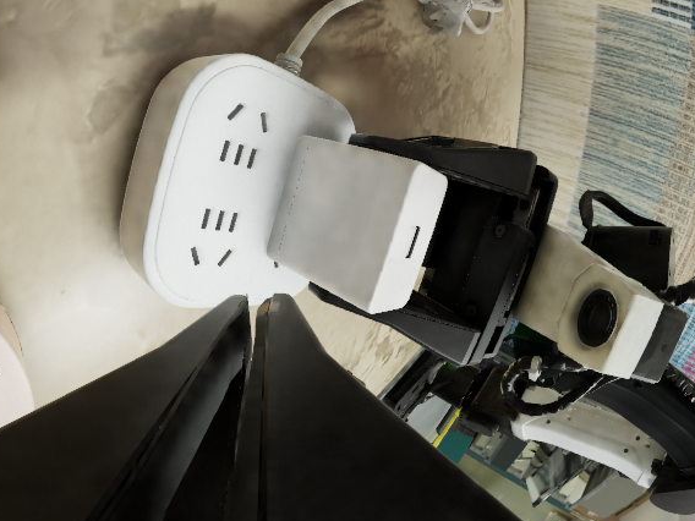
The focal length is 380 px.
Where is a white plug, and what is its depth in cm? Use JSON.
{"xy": [376, 237], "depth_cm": 12.2}
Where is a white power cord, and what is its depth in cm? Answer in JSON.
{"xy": [334, 9], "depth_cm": 15.1}
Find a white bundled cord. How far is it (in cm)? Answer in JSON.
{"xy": [449, 10], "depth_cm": 20.0}
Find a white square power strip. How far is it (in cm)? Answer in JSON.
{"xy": [258, 109], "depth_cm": 12.8}
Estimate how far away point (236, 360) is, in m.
0.06
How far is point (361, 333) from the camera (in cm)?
32.2
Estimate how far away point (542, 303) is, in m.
0.15
